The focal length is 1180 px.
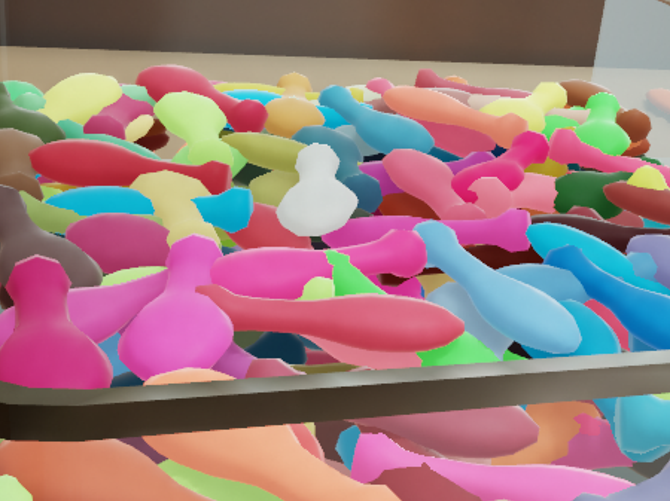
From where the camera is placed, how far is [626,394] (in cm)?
9.8

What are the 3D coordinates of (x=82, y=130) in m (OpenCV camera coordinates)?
(-0.049, -0.023, 0.234)

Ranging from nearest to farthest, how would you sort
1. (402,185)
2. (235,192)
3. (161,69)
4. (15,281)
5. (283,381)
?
(283,381), (15,281), (235,192), (402,185), (161,69)

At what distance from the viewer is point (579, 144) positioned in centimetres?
23.7

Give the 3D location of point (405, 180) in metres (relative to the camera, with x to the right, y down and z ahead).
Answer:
(0.013, -0.013, 0.214)

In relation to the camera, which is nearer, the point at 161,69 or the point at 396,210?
the point at 396,210

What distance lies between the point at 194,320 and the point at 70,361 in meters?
0.017

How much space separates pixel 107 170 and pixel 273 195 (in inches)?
1.16

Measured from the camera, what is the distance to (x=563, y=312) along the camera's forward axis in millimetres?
164

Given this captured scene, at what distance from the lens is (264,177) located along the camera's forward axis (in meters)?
0.221

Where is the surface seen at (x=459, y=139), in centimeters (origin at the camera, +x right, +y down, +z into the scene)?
(2.6, -2.4, 25.0)

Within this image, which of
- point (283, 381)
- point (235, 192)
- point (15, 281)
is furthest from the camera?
point (235, 192)

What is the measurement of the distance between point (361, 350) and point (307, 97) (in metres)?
0.115

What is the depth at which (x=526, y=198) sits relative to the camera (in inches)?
8.50

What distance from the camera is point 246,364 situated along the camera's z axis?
0.155 metres

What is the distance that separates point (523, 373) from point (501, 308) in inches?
2.71

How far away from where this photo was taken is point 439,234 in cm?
18.2

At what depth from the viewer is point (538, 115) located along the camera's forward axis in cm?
25.2

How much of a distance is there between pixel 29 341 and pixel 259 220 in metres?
0.061

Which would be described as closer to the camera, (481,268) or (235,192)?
(481,268)

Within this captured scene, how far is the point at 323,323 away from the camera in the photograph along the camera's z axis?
0.155 meters

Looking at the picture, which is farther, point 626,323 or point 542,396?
point 626,323
